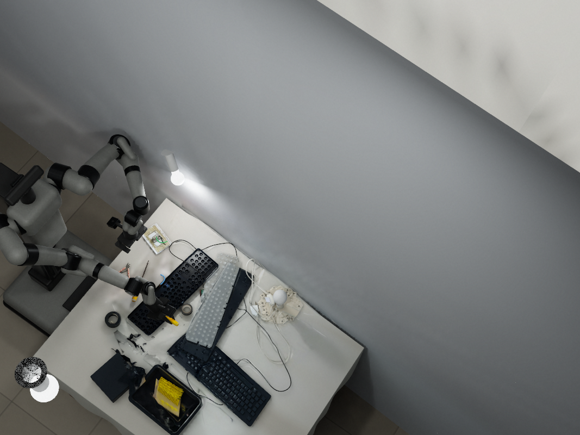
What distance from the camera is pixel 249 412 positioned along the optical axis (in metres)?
3.35

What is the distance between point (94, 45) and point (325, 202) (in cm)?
103.8

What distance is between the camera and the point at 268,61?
2.29 meters

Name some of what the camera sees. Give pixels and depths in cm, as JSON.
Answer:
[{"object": "black tray", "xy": [188, 411], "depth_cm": 331.0}, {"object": "black box", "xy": [112, 380], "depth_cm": 333.6}, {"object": "black keyboard shell", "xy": [176, 283], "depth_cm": 355.9}, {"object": "beige perforated mat", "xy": [293, 311], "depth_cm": 355.8}, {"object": "yellow brush", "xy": [163, 394], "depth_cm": 333.5}, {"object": "translucent keyboard membrane", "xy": [206, 309], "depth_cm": 351.2}]

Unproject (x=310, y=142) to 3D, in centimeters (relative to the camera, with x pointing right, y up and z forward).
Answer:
(6.1, 22.7, 249.2)

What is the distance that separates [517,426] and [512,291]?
0.97m

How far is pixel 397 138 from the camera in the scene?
7.123 feet

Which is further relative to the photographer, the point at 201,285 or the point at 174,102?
the point at 201,285

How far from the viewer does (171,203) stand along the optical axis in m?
3.73

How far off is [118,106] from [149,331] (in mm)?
942

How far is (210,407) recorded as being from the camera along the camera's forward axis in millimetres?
3367

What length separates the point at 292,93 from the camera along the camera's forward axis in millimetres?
2340

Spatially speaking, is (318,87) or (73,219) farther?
(73,219)

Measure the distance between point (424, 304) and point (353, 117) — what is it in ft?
2.89

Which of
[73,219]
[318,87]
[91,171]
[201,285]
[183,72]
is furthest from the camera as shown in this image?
[73,219]

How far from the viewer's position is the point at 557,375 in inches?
102.25

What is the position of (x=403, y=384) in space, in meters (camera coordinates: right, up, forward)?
(0.494, -0.728, 3.608)

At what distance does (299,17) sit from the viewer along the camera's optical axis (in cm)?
204.0
